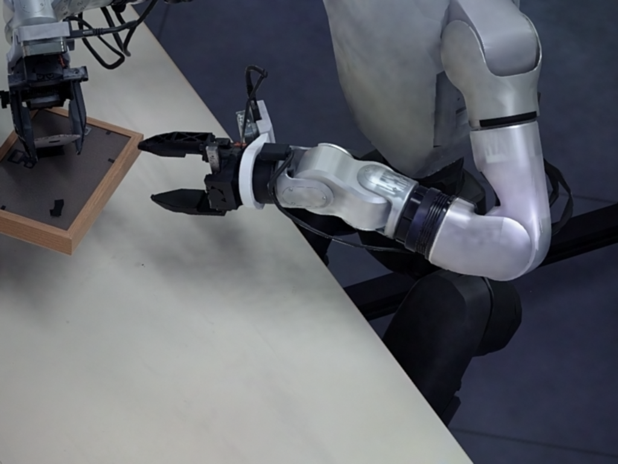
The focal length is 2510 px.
How far from point (598, 329) is point (156, 50)? Report lengths in meters. Roughly is fine.
1.1 m.
Judge whether point (180, 170) lies more than 4 m away from the camera. (yes/no)
No.
Which sits further from the lens, point (38, 87) or point (598, 329)?
Point (598, 329).
Please report how much more distance separates the camera from point (287, 13) than from point (489, 256). Report lengths in meters. Roughly is fine.
1.7 m.
